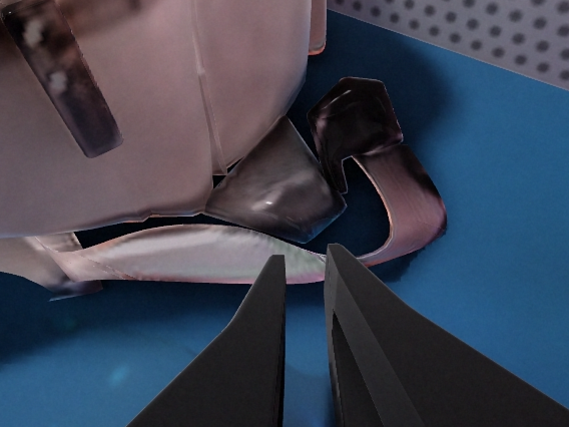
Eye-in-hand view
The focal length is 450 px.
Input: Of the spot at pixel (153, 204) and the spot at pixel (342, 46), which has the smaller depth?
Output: The spot at pixel (153, 204), I think.
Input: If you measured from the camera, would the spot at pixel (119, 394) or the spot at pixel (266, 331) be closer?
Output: It looks like the spot at pixel (266, 331) is nearer.
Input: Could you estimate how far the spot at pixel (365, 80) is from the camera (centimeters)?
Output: The camera is 16.5 cm from the spot at pixel (365, 80).
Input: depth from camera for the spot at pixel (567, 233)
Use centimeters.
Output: Maybe 17.0 cm.
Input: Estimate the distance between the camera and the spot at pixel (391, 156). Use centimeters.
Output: Roughly 17.4 cm.
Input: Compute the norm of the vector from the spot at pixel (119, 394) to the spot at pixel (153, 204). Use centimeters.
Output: ~6.1 cm
